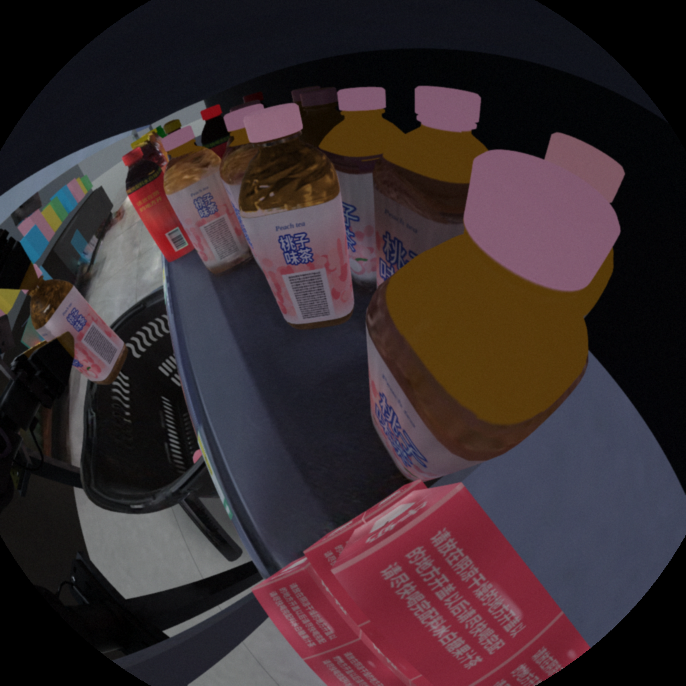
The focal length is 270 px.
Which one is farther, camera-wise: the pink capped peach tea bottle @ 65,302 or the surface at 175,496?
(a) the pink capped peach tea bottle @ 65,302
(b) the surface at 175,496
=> (b) the surface at 175,496
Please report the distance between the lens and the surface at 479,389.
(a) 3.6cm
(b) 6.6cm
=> (b) 6.6cm
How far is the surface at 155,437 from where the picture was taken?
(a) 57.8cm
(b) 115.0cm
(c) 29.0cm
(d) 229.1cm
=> (a) 57.8cm
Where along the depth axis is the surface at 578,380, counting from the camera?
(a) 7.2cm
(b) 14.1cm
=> (a) 7.2cm
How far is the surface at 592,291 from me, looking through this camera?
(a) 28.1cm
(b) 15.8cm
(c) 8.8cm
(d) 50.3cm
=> (c) 8.8cm
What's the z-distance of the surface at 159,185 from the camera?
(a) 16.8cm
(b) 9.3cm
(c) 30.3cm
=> (c) 30.3cm
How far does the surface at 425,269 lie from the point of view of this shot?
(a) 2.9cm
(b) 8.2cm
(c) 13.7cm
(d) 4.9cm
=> (b) 8.2cm
